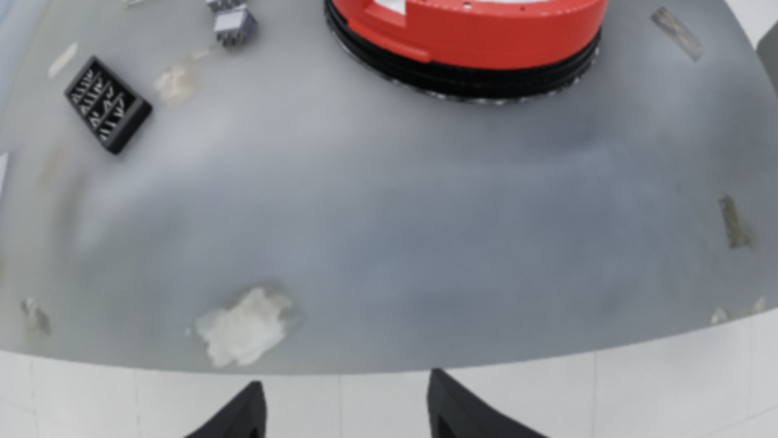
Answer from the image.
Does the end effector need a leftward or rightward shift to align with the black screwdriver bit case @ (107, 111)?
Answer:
Left.
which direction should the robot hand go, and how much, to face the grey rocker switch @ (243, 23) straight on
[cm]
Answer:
Left by 8 centimetres / up by 16 centimetres.
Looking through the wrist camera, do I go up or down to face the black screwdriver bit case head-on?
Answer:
Up.
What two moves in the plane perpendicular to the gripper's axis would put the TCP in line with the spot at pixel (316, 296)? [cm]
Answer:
Left by 2 centimetres / down by 3 centimetres.
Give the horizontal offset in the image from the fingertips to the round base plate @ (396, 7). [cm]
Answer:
Right by 4 centimetres.
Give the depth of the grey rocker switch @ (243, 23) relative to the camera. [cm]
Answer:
About 26 centimetres.
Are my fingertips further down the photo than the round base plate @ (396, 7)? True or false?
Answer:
True.
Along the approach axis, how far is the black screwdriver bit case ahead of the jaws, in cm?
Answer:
About 23 centimetres.
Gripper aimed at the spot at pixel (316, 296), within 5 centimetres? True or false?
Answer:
True.
